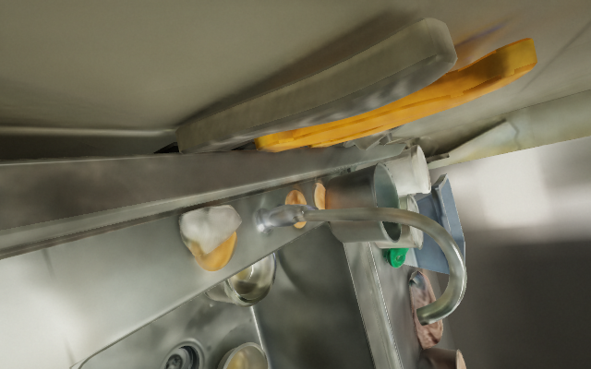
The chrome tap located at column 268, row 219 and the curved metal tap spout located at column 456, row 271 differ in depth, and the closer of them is the curved metal tap spout.
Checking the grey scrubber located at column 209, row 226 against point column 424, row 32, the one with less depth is point column 424, row 32.
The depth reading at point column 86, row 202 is eleven centimetres.
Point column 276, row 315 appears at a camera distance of seventy-eight centimetres.
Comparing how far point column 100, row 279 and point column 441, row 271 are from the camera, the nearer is point column 100, row 279.
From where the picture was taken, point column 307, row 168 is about twenty-seven centimetres away.
